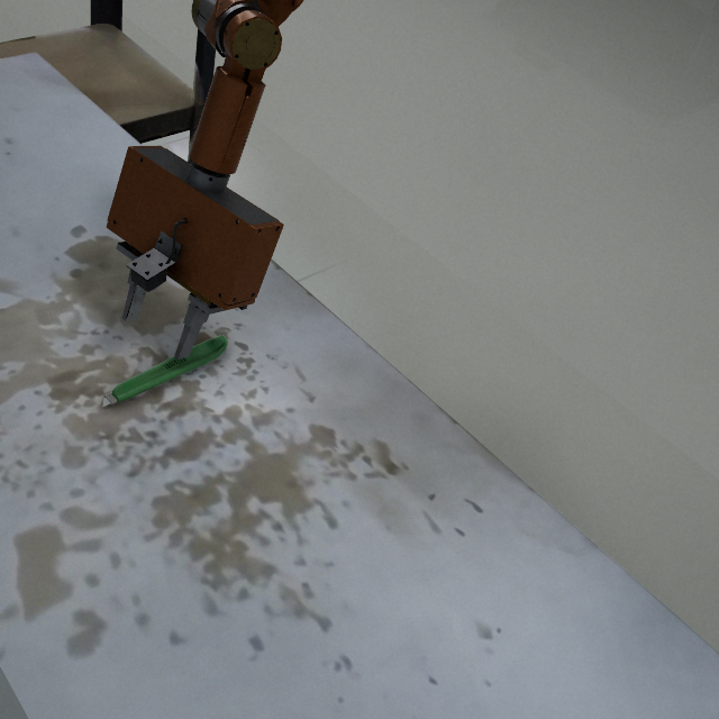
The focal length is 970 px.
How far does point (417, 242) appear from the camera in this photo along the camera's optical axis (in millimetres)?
2399

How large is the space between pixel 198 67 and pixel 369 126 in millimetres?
1198

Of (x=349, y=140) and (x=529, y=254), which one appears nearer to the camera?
(x=529, y=254)

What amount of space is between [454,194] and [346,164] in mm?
300

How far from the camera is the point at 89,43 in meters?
1.731

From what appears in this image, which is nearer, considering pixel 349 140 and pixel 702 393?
pixel 702 393

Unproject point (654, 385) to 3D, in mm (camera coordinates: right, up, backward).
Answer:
(664, -59, -2175)

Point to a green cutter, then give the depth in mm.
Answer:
[149,379], 915 mm

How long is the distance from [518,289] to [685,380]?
441 mm

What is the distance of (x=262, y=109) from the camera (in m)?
2.714

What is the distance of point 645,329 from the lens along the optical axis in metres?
2.318

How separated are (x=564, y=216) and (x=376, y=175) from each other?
519mm

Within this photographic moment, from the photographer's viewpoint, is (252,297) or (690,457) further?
(690,457)

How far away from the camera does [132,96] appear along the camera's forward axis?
1.631m

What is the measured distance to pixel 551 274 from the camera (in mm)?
2407

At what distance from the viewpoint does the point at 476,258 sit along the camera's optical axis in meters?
2.395

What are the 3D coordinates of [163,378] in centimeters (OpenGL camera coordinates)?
(-18.7, -1.8, -92.2)

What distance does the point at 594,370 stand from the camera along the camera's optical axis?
7.136 feet
